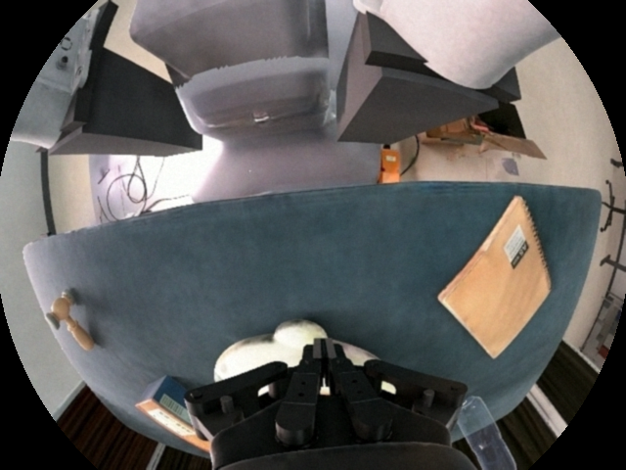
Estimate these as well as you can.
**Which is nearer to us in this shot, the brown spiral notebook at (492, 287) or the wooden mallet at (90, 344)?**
the brown spiral notebook

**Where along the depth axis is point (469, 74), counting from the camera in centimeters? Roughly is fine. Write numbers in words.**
eleven centimetres

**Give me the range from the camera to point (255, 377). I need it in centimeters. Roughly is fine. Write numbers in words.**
nine centimetres

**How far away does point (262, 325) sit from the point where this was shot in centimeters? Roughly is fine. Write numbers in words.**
twenty centimetres

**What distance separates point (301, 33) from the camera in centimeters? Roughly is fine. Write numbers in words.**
twenty centimetres

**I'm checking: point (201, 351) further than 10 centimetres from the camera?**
yes

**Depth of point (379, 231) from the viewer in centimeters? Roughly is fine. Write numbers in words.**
eighteen centimetres

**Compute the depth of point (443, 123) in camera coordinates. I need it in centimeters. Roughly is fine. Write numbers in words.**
twenty-six centimetres

